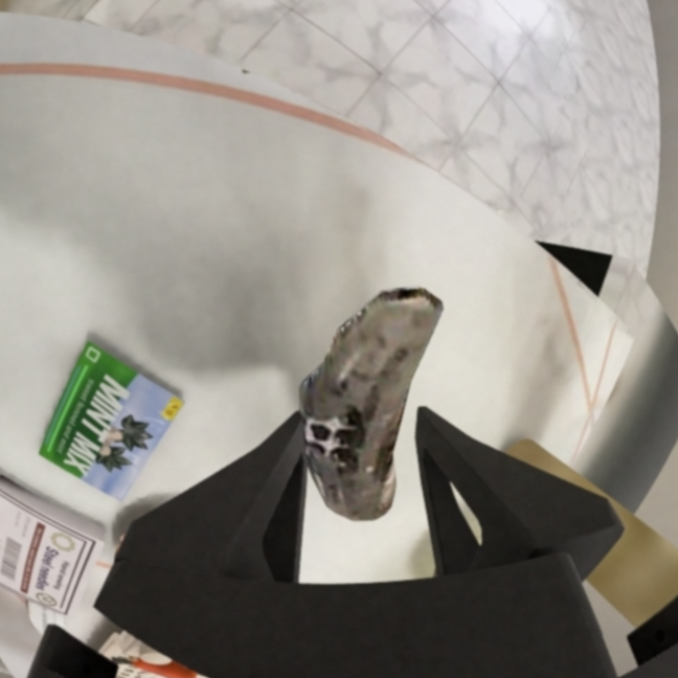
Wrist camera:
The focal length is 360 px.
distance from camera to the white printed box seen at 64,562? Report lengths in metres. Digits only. 0.126
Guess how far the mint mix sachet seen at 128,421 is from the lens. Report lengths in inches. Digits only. 4.9
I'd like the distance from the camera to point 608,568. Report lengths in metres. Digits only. 0.120
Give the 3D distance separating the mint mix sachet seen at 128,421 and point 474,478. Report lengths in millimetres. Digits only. 124
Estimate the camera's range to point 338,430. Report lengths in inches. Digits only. 4.2
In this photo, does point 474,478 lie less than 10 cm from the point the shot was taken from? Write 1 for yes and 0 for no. 1
